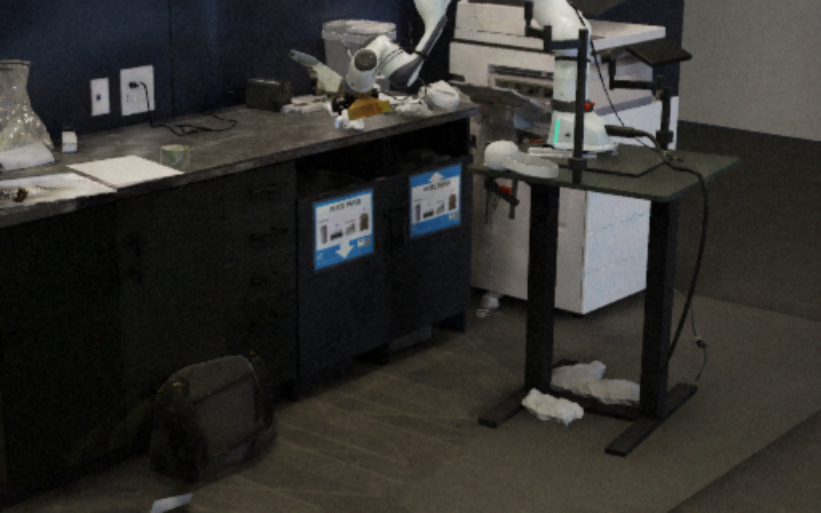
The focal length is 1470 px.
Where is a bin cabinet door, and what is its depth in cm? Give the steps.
Location: (356, 258)
Endpoints: (343, 187), (343, 360)
Size in the image = 360 - 187 = 173 px
Real size: about 59.5 cm
Distance from the camera = focal length * real size / size in the image = 1470 * 59.5 / 173 = 505.6 cm
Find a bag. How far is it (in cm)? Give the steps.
Location: (186, 411)
Endpoints: (150, 435), (272, 404)
Size in the image = sqrt((272 - 150)^2 + (435 - 404)^2) = 126 px
Real size: about 38.3 cm
Distance from the camera = focal length * real size / size in the image = 1470 * 38.3 / 126 = 446.8 cm
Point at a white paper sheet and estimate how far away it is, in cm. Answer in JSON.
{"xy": [129, 165], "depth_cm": 426.7}
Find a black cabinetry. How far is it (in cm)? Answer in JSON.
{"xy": [247, 234], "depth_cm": 447.1}
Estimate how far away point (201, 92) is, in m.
5.04
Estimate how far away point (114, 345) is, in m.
4.14
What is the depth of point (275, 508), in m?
4.06
